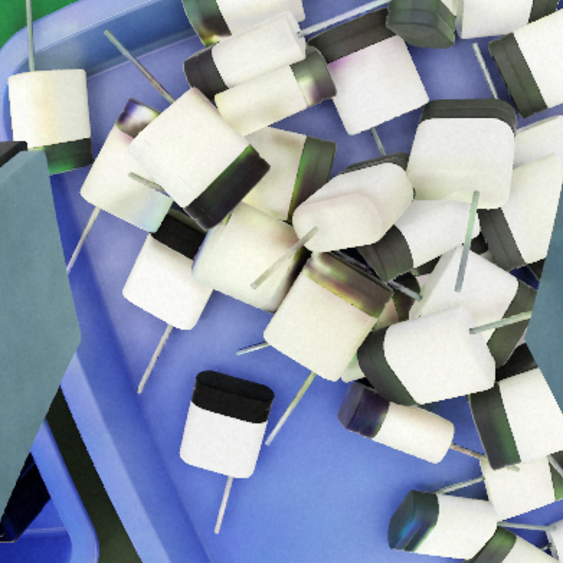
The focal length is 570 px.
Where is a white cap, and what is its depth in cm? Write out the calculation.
Pixel: (223, 411)
Opposite edges: (181, 442), (256, 463)
Span in pixels = √((256 - 181)² + (463 - 442)²) = 78 px
Actual span ≈ 3.9 cm
Depth = focal length · actual span / span in pixels = 570 · 3.9 / 78 = 28.5 cm
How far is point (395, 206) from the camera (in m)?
0.218
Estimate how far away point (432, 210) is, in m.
0.230
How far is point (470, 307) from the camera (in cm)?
23.3
